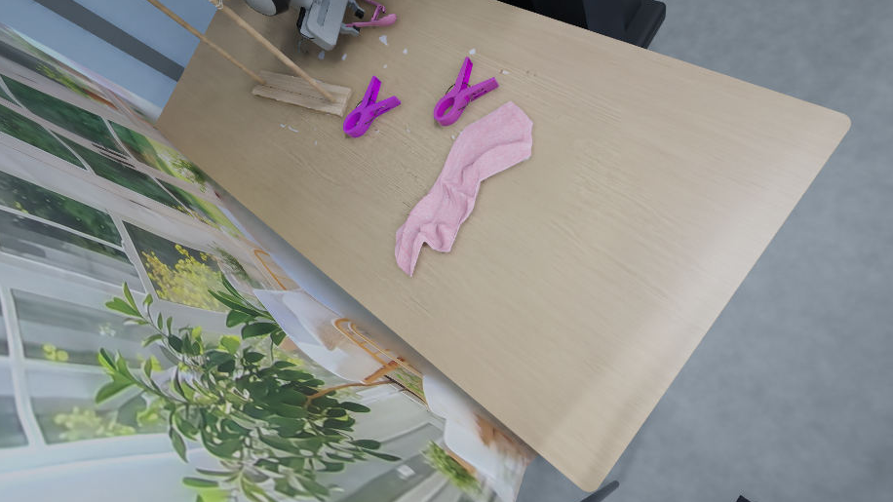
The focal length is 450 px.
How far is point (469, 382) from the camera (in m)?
0.849
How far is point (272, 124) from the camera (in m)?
1.195
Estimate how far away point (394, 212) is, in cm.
98.6
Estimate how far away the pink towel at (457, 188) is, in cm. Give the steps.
True span ~ 40.0 cm
Endpoints: (396, 260), (523, 112)
Span in the image = sqrt((523 - 396)**2 + (260 - 112)**2) = 195 px
Depth = focal length * true span / span in the image = 450 * 40.0 / 195 = 92.3 cm
